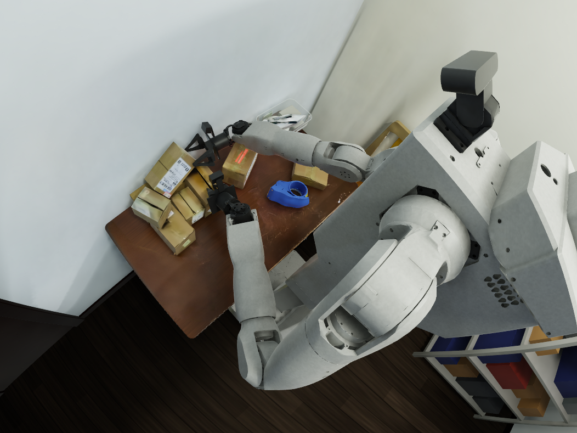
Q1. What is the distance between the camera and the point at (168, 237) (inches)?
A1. 37.7 inches

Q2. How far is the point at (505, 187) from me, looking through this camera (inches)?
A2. 13.7 inches

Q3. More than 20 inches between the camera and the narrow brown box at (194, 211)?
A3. yes

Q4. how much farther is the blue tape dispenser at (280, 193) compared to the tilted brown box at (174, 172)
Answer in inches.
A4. 8.1 inches

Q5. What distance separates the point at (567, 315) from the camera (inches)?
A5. 9.9 inches

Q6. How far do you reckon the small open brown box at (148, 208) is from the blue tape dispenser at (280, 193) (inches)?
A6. 20.0 inches

